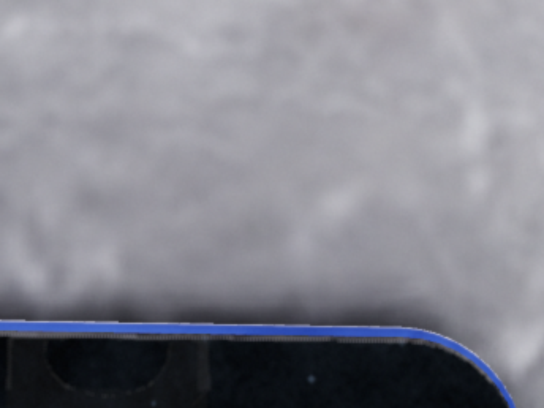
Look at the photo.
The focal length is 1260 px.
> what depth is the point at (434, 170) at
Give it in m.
About 0.123 m.
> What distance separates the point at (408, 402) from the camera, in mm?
About 112 mm.
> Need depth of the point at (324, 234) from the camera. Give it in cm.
About 12.1 cm.
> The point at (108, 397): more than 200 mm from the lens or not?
No.
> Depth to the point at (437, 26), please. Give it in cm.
About 12.5 cm.
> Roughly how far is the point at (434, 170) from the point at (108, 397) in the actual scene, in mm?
About 39 mm.
